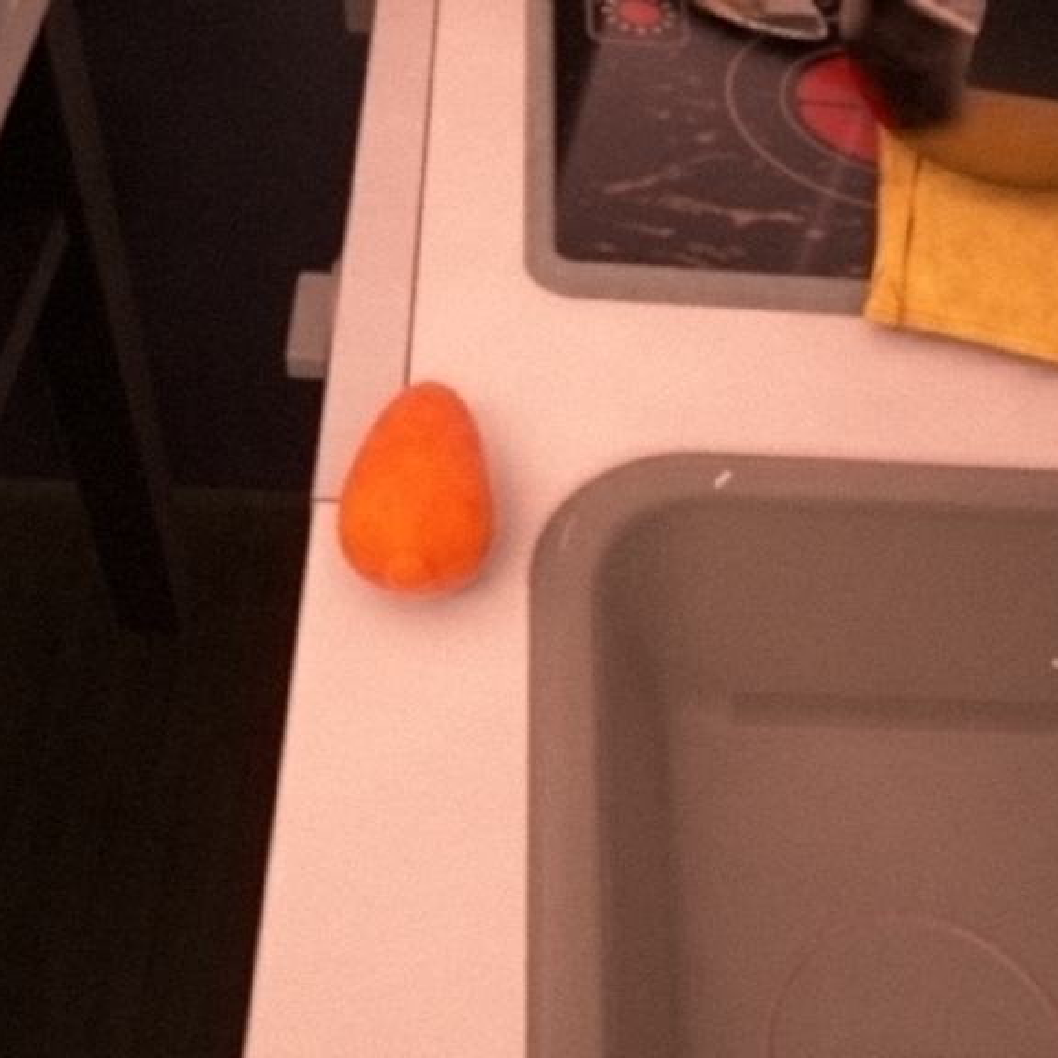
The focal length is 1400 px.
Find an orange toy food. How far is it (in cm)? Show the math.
Location: (432, 450)
Edge pixels: (341, 488), (494, 488)
Apparent size = 494 - 341 = 153 px
Actual size ≈ 3.0 cm
Depth = focal length × actual size / apparent size = 1400 × 3.0 / 153 = 27.5 cm
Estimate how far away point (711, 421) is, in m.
0.334
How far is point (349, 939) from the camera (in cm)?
24.6
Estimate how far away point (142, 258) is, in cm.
77.9
